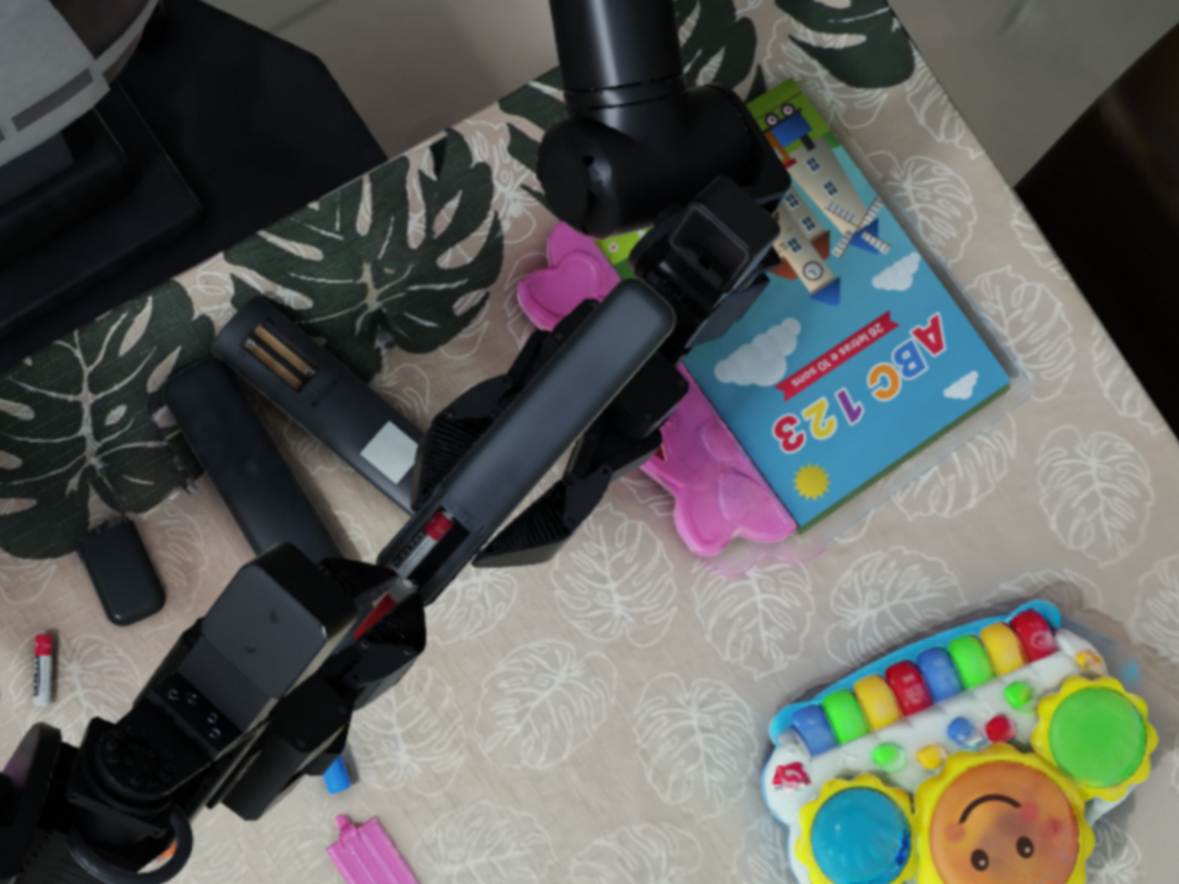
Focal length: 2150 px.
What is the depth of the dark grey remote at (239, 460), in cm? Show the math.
True span: about 4.7 cm
Endpoints: (209, 479), (274, 440)
Span in the image = sqrt((274 - 209)^2 + (479 - 440)^2) = 76 px
Depth = focal length * true span / span in the image = 2150 * 4.7 / 76 = 133.0 cm
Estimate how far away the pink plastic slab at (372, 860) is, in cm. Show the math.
True span: about 3.8 cm
Endpoints: (344, 879), (395, 845)
Span in the image = sqrt((395 - 344)^2 + (879 - 845)^2) = 61 px
Depth = focal length * true span / span in the image = 2150 * 3.8 / 61 = 133.9 cm
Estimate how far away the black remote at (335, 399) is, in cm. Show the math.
True span: about 4.8 cm
Endpoints: (308, 433), (355, 375)
Span in the image = sqrt((355 - 308)^2 + (433 - 375)^2) = 75 px
Depth = focal length * true span / span in the image = 2150 * 4.8 / 75 = 137.6 cm
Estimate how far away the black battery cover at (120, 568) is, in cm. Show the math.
True span: about 6.6 cm
Endpoints: (101, 523), (142, 619)
Span in the image = sqrt((142 - 101)^2 + (619 - 523)^2) = 104 px
Depth = focal length * true span / span in the image = 2150 * 6.6 / 104 = 136.4 cm
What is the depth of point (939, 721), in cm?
134.0
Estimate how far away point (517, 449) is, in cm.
111.8
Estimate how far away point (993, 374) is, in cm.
141.8
